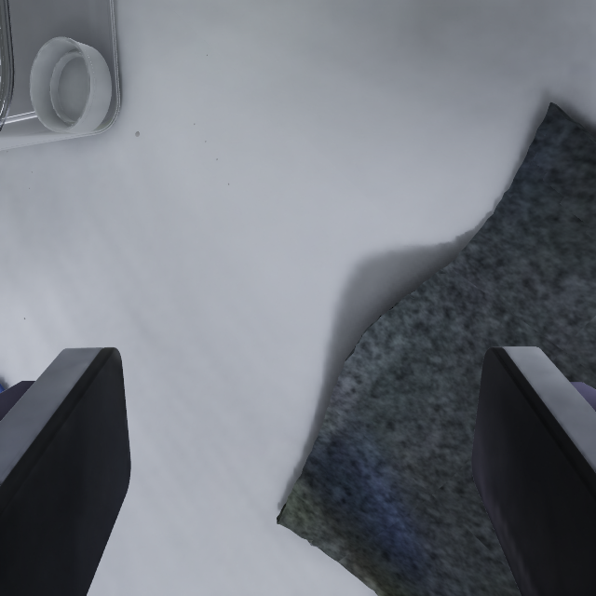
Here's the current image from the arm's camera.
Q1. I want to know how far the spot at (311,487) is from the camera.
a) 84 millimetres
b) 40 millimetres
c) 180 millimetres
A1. c) 180 millimetres

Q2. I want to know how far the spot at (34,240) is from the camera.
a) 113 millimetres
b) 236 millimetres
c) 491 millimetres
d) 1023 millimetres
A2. b) 236 millimetres

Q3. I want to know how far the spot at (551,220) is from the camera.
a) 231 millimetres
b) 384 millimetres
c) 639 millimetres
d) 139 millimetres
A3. d) 139 millimetres

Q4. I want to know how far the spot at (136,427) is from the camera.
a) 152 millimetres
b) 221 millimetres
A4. b) 221 millimetres

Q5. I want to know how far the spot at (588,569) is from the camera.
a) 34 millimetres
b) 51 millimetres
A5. b) 51 millimetres

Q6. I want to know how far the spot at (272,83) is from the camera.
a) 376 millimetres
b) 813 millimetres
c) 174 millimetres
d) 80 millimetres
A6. c) 174 millimetres

